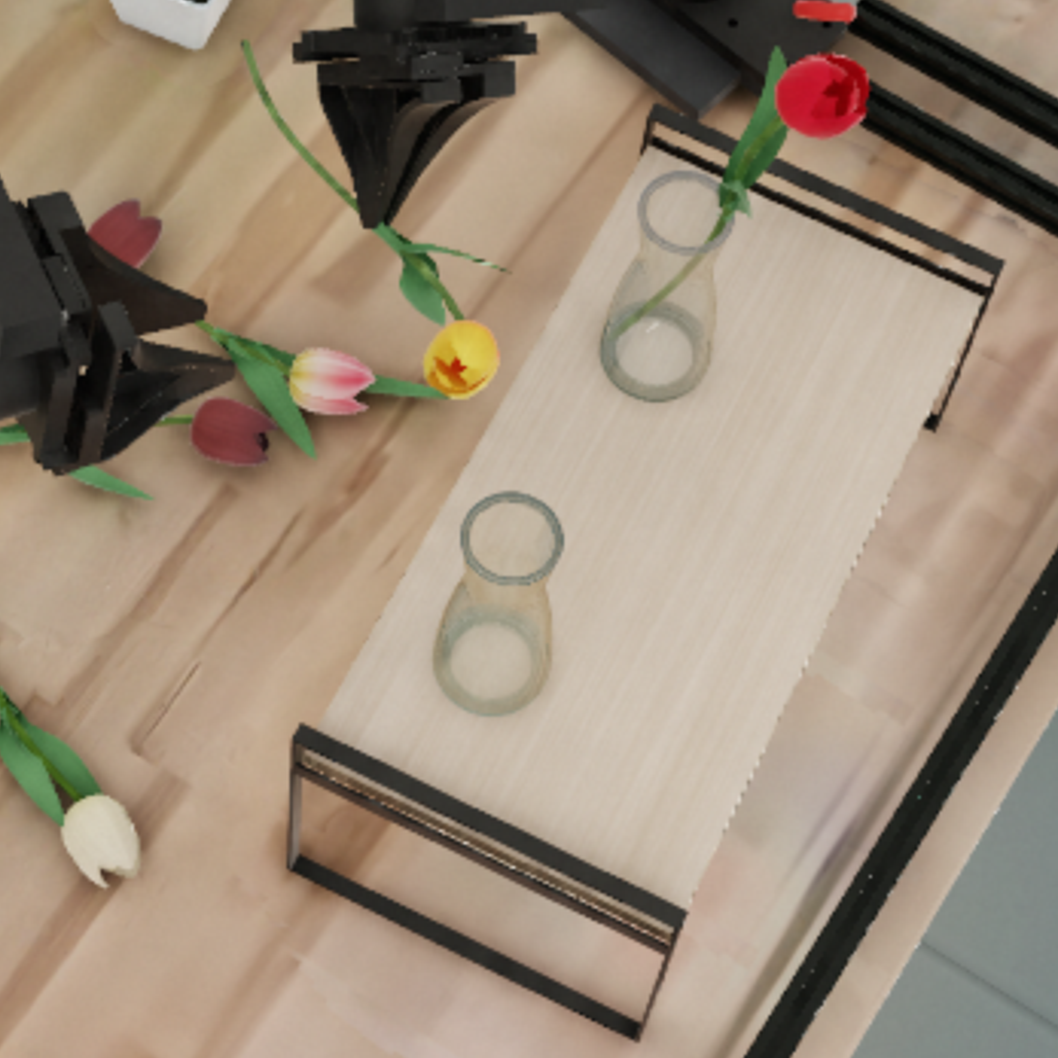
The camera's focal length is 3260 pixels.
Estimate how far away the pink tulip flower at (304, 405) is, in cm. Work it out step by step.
Actual size ≈ 5.4 cm
Edge pixels: (292, 438), (328, 347)
Size in the image = √((328 - 292)² + (438 - 347)²) = 98 px
Depth = focal length × actual size / size in the image = 3260 × 5.4 / 98 = 179.6 cm
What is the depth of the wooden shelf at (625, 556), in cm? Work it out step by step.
Actual size ≈ 19.7 cm
Edge pixels: (460, 476), (813, 648)
Size in the image = √((813 - 460)² + (648 - 476)²) = 393 px
Depth = focal length × actual size / size in the image = 3260 × 19.7 / 393 = 163.4 cm
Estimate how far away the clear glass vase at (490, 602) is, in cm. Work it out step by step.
Actual size ≈ 4.8 cm
Edge pixels: (448, 598), (551, 609)
Size in the image = √((551 - 448)² + (609 - 598)²) = 104 px
Depth = focal length × actual size / size in the image = 3260 × 4.8 / 104 = 150.5 cm
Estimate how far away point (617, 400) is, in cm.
167.2
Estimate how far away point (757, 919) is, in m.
1.702
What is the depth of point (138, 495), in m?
1.768
